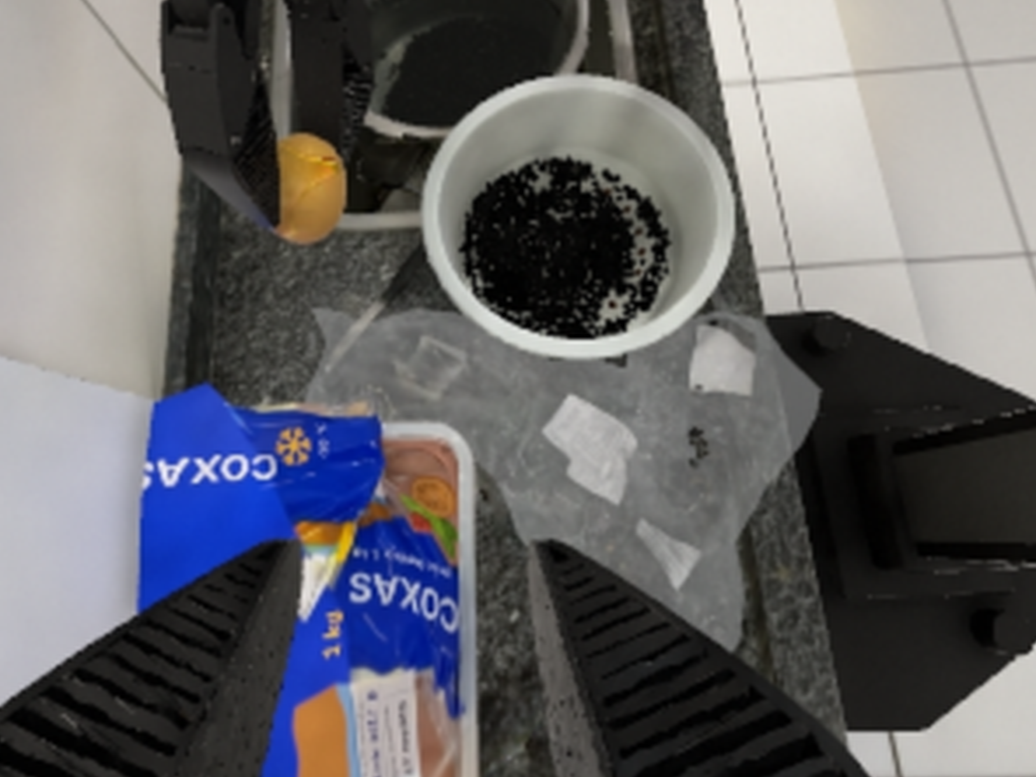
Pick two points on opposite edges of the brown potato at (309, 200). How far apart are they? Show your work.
Physical size ≈ 4.7 cm
Edges: (308, 241), (312, 136)
Size in pixels = √((312 − 308)² + (241 − 136)²) = 105 px
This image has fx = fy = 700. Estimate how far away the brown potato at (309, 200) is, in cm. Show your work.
Distance from the camera = focal length × physical size ÷ size in pixels = 700 × 4.7 ÷ 105 = 31.3 cm
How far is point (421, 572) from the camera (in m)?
0.466
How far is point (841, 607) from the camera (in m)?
0.964
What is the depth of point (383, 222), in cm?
69.1
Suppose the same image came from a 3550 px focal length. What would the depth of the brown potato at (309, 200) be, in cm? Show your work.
Distance from the camera = focal length × physical size ÷ size in pixels = 3550 × 4.7 ÷ 105 = 158.9 cm
